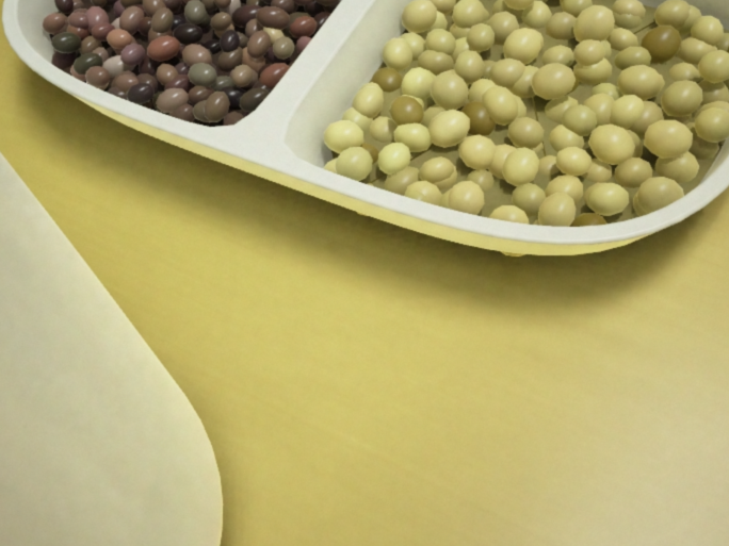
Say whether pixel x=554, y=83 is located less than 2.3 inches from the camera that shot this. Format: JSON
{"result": false}
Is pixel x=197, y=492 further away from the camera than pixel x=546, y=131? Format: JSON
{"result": false}
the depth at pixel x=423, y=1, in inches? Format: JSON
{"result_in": 6.3}
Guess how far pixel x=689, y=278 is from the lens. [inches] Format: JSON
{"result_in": 5.4}
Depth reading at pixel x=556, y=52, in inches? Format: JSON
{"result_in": 6.1}
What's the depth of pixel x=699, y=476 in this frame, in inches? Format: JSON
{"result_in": 4.6}
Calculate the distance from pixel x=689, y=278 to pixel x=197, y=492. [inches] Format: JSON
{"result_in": 3.6}
